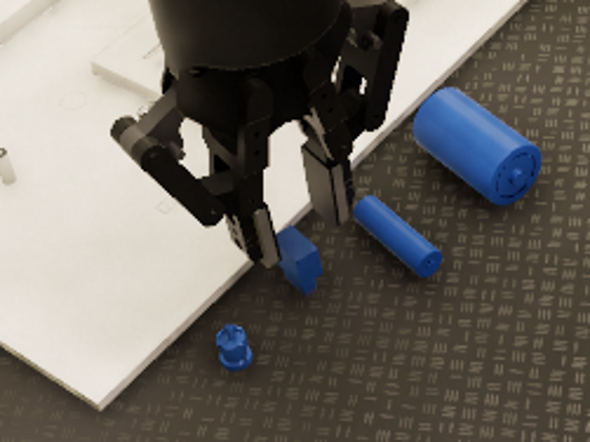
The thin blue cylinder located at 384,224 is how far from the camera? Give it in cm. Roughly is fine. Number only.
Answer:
69
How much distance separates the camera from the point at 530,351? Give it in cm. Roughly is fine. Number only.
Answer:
65
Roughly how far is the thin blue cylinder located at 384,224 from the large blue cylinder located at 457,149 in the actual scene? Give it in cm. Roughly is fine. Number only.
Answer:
5
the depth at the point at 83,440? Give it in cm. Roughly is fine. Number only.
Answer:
65
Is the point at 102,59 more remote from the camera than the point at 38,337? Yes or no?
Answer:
Yes
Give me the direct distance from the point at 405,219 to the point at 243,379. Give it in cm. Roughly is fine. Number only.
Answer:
12
